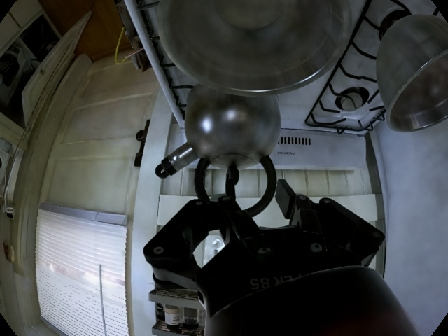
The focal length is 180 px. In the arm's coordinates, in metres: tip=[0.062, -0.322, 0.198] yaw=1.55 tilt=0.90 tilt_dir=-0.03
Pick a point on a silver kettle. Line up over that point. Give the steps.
Silver kettle: pixel (229, 127)
Spot straight below the gripper: (250, 95)
Offset right in the picture ≈ -0.022 m
Offset up in the picture ≈ -0.060 m
Picture right, in the arm's axes = (cos(yaw), sin(yaw)) = (cos(1.55), sin(1.55)) = (0.021, 1.000)
Picture up, in the arm's axes = (-sin(yaw), cos(yaw)) = (-1.000, 0.021)
Move = offset right × picture right + offset up × picture up = -0.022 × (0.021, 1.000) + (-0.060) × (-1.000, 0.021) = (0.060, -0.023) m
Goal = tip + move = (0.062, -0.322) + (0.060, -0.023) = (0.122, -0.345) m
Distance to move = √(0.060² + (-0.023)²) = 0.064 m
Already lined up (within 0.02 m)? 0.064 ≥ 0.02, so no
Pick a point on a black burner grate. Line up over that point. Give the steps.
Black burner grate: pixel (351, 42)
Spot straight below the gripper: (250, 95)
Offset right in the picture ≈ 0.181 m
Offset up in the picture ≈ 0.048 m
Picture right, in the arm's axes = (cos(yaw), sin(yaw)) = (cos(1.55), sin(1.55)) = (0.021, 1.000)
Picture up, in the arm's axes = (-sin(yaw), cos(yaw)) = (-1.000, 0.021)
Move = offset right × picture right + offset up × picture up = 0.181 × (0.021, 1.000) + 0.048 × (-1.000, 0.021) = (-0.044, 0.182) m
Goal = tip + move = (0.062, -0.322) + (-0.044, 0.182) = (0.018, -0.140) m
Distance to move = √((-0.044)² + 0.182²) = 0.187 m
Already lined up (within 0.02 m)? 0.187 ≥ 0.02, so no
